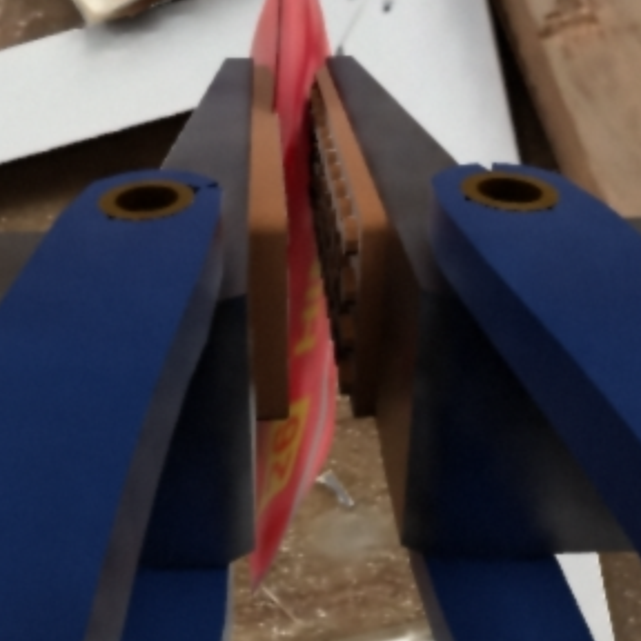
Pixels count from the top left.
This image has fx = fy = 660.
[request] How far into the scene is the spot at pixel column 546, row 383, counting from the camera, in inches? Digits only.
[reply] 1.2
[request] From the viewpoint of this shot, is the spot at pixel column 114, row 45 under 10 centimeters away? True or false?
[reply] False
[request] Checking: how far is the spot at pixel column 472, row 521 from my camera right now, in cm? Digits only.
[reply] 5.2
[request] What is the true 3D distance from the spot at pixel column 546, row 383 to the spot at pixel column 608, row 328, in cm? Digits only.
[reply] 0.4
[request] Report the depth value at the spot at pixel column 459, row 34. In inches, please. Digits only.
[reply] 10.4
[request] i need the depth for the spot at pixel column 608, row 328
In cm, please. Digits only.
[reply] 3.0
